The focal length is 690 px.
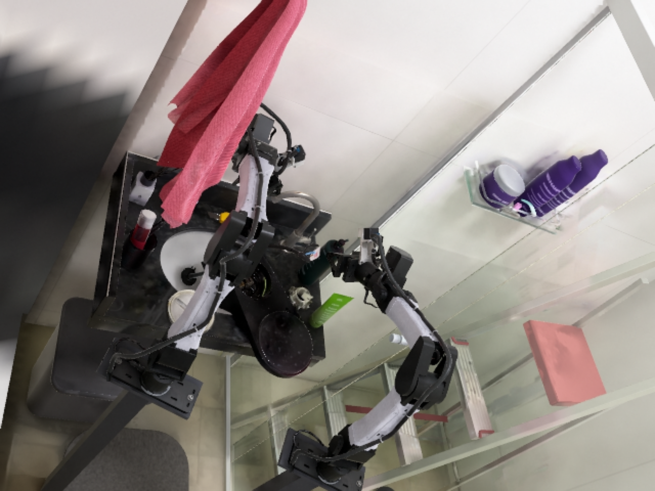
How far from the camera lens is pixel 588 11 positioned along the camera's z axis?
4.808 ft

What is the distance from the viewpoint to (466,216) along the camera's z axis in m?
2.05

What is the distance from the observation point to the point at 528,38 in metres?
1.51

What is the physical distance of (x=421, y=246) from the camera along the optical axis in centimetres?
216.6

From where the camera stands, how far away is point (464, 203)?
2.00 meters

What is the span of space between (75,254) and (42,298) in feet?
0.98

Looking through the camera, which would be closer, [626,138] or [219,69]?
[219,69]

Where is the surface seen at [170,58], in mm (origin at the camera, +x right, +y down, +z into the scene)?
(-337, -400, 1473)

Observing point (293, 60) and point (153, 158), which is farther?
point (153, 158)

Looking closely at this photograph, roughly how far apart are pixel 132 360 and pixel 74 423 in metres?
0.94

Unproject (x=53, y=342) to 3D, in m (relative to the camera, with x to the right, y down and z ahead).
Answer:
(-0.813, 0.287, 2.040)

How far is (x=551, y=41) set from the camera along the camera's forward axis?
152.4cm

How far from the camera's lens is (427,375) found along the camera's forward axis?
139.6cm

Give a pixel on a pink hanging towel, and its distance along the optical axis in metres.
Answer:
(221, 110), 1.123 metres

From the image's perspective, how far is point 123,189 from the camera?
163.6cm

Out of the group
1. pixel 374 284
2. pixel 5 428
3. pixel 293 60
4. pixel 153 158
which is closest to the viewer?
pixel 293 60

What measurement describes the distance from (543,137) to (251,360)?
150.2 cm

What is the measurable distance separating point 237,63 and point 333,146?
1.879 ft
